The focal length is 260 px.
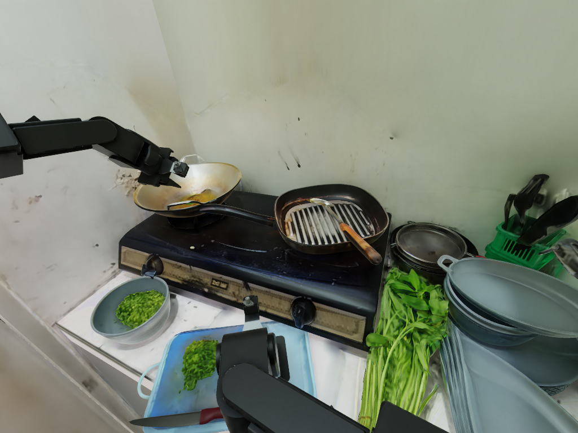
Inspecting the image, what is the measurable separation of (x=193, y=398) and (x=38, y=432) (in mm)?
672

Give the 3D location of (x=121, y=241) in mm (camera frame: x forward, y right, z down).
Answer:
(733, -475, 71)

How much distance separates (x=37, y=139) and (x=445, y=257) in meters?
0.79

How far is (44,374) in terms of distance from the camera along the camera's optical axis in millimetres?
721

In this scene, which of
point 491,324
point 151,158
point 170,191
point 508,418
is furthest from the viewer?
point 170,191

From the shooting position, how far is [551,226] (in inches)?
17.59

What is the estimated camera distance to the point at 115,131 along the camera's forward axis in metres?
0.52

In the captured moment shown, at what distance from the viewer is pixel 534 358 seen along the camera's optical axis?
0.46 metres

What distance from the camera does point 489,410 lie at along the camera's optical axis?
379mm

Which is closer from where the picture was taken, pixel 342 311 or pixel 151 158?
pixel 342 311

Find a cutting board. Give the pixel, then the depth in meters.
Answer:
[170, 387], 0.476 meters

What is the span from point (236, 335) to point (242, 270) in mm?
257

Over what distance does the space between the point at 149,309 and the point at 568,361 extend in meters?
0.83

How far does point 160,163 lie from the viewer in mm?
631

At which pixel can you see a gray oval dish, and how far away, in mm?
[535,302], 458 mm

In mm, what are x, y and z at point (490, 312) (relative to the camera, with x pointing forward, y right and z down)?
(441, 343, 163)

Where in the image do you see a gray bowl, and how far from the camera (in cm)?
(104, 324), 58.9 cm

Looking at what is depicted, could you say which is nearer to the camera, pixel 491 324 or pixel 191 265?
pixel 491 324

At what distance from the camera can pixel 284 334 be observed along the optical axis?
22.50 inches

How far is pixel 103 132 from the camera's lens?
504 millimetres
